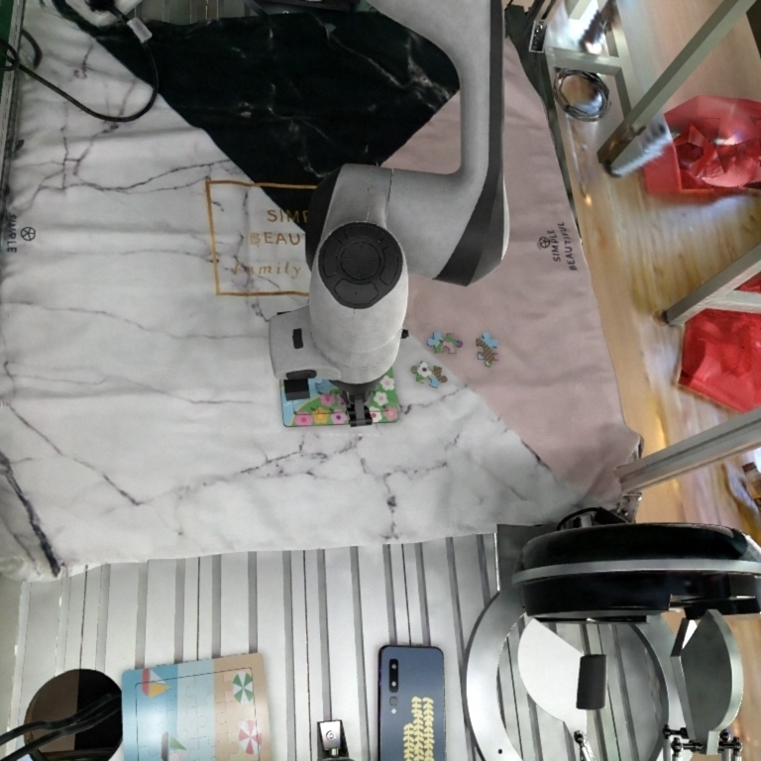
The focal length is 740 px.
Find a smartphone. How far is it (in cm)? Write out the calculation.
Pixel: (403, 670)
Edge pixels: (377, 702), (444, 702)
Span in the image = 444 - 377 = 67 px
Actual span ~ 7.6 cm
Distance = focal length * actual span / span in the image = 740 * 7.6 / 67 = 83.9 cm
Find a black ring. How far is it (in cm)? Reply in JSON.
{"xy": [637, 569], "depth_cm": 67.0}
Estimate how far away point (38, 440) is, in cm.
83.6
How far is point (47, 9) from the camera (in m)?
1.04
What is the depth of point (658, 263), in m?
2.10
